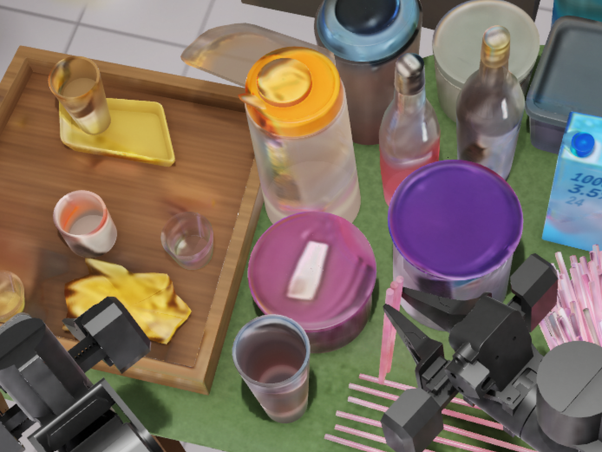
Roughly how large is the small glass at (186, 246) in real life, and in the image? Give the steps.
Physical size ≈ 6.9 cm
Edges: (186, 211), (186, 268)
Size in the image = 268 - 211 = 57 px
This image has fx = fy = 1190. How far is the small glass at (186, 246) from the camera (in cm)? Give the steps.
Distance from the camera = focal length * physical size / size in the image = 1190 * 6.9 / 57 = 144.1 cm
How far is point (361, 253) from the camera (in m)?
1.34
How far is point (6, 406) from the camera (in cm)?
110.1
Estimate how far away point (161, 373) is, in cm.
137.4
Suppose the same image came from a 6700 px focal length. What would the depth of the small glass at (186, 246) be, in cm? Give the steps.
Distance from the camera = focal length * physical size / size in the image = 6700 * 6.9 / 57 = 811.1 cm
